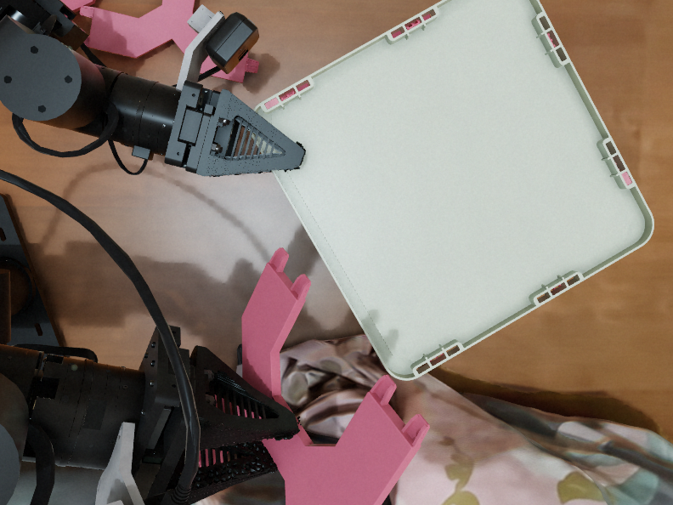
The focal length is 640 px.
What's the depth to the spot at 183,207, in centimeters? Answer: Roughly 72.3 centimetres
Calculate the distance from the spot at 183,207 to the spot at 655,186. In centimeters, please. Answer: Roughly 55.6 centimetres
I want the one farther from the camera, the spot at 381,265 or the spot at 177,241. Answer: The spot at 177,241
